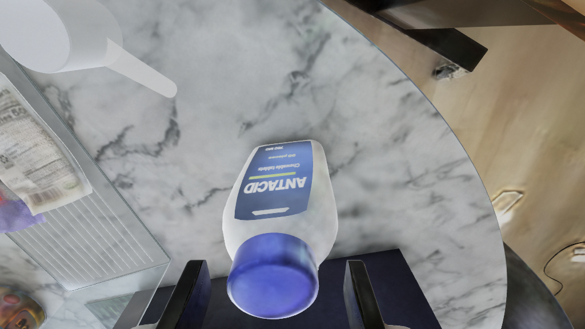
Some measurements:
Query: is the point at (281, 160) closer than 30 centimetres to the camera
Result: Yes
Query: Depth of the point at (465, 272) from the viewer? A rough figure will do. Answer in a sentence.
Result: It's 30 centimetres away.
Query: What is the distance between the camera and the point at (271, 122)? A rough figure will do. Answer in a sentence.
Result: The camera is 22 centimetres from the point at (271, 122).
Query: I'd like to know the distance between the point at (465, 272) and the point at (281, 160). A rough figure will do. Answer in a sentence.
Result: It's about 26 centimetres.
